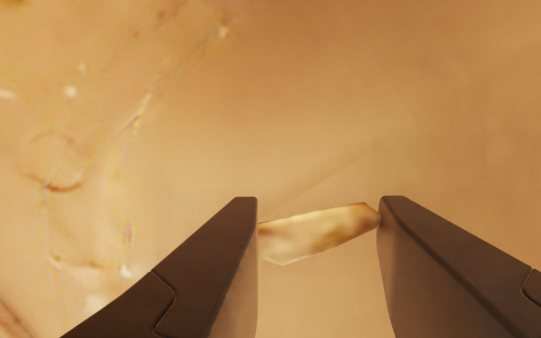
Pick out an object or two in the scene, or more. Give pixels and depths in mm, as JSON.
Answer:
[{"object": "tan offcut", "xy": [344, 221], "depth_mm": 107}]

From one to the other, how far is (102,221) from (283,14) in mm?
85

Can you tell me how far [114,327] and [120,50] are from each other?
125 mm

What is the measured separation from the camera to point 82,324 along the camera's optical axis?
6.3 cm

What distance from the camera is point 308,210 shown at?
0.618 ft

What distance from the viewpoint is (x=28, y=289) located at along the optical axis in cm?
20.1

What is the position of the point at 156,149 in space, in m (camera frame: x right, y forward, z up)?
(-0.034, 0.183, 0.006)

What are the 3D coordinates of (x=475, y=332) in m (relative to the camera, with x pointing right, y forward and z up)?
(0.023, 0.070, -0.019)

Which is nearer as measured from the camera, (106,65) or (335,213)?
(335,213)

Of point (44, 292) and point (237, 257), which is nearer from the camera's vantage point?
point (237, 257)

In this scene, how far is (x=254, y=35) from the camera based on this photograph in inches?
6.73

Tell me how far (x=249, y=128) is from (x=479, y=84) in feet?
0.22

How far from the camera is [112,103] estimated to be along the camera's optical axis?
0.18 meters

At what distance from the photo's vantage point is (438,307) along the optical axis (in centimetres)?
8.0

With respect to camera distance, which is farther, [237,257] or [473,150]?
[473,150]

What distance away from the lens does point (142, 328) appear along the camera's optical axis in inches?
2.43

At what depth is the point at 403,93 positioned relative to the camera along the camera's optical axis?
0.17 metres

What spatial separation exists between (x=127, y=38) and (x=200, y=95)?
2.6 centimetres
